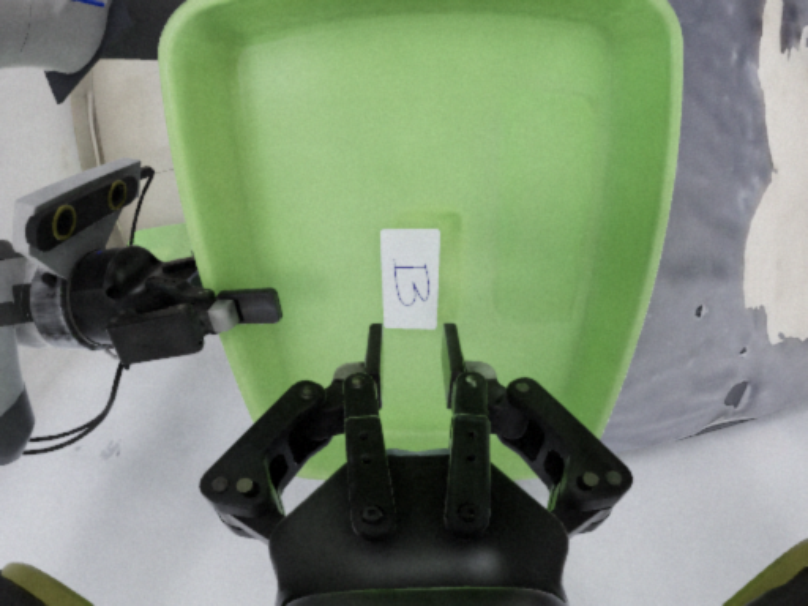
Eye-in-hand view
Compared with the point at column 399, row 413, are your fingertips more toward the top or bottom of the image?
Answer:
Top
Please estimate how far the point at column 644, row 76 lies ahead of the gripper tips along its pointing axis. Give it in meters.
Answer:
0.046 meters
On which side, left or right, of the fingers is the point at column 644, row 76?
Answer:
Right
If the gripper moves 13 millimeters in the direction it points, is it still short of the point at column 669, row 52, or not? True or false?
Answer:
True
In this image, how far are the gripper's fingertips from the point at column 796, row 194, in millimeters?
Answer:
375 millimeters
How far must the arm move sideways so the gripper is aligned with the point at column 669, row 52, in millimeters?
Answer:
130 millimeters to the right
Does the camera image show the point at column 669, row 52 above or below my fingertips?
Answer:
Above
